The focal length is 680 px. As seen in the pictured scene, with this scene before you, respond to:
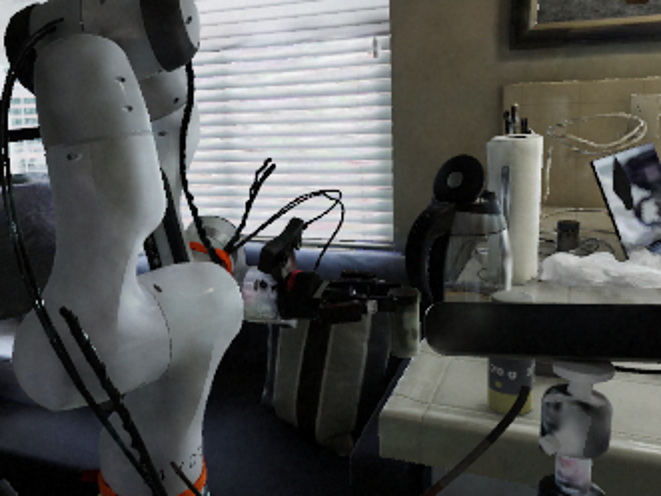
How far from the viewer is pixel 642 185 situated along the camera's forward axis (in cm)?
163.3

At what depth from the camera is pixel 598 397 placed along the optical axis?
0.406 metres

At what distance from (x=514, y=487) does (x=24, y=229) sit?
1758 millimetres

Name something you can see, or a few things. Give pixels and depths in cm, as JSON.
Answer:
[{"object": "laptop", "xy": [630, 209], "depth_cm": 156.2}, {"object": "white paper towel roll", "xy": [524, 215], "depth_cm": 139.0}, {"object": "white plastic bag", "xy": [584, 271], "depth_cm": 137.6}]

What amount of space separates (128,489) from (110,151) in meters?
0.340

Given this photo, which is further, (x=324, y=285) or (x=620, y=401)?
(x=324, y=285)

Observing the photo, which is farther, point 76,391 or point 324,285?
point 324,285

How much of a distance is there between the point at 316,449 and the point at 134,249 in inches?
49.53

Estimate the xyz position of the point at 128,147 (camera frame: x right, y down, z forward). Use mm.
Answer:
(-193, -96, 626)

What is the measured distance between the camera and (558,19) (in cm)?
198.1

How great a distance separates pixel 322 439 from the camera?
1.688m

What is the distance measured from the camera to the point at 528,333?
1.311ft

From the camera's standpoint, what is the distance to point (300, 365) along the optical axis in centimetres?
174.2

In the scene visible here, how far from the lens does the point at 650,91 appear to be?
1962mm

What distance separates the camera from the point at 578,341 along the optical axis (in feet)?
1.294

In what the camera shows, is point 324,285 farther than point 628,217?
No

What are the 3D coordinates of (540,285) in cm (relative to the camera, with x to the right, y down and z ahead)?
(40.1, 7.1, 140.6)

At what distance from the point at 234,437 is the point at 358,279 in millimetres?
940
